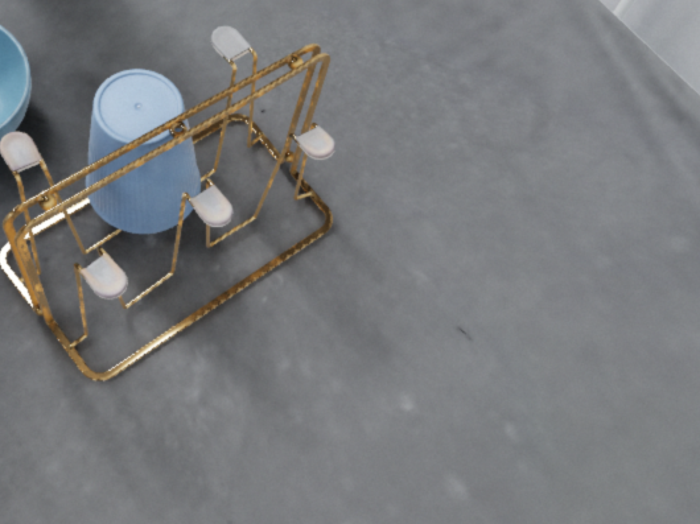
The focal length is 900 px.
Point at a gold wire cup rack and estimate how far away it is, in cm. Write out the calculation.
Pixel: (19, 144)
Edges: (14, 286), (326, 75)
Span in the image = sqrt((326 - 14)**2 + (286 - 75)**2) = 377 px
Real span ~ 25.2 cm
Distance = focal length * real span / span in the image = 900 * 25.2 / 377 = 60.2 cm
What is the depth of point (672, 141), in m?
0.830
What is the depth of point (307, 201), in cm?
73.7
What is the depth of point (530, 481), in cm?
68.0
